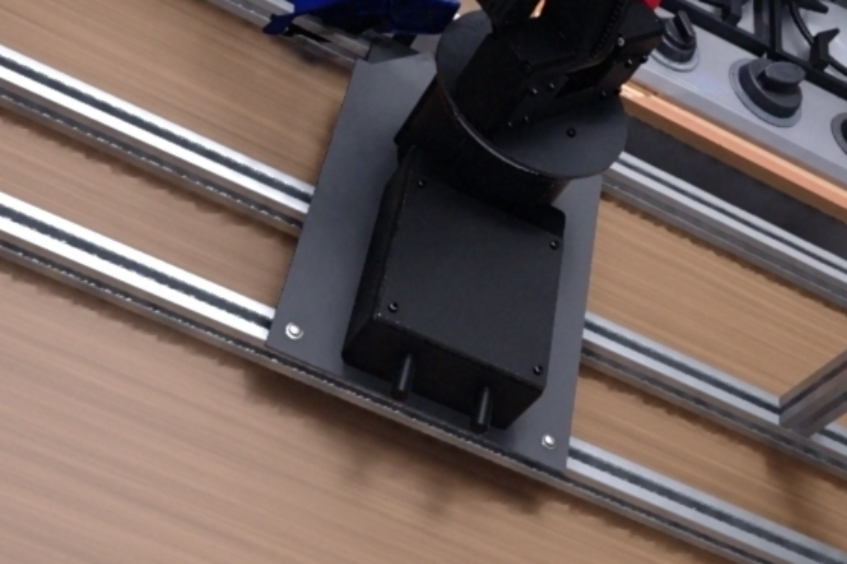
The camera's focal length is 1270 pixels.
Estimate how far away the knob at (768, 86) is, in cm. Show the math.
True span ≈ 4.5 cm
Opposite edges: (739, 81), (801, 93)
Span in pixels = √((801 - 739)² + (93 - 81)²) = 63 px
Distance from the camera = focal length · true span / span in pixels = 1270 · 4.5 / 63 = 90.7 cm
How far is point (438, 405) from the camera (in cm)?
59.8
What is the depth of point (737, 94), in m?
0.860
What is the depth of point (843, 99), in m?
0.913
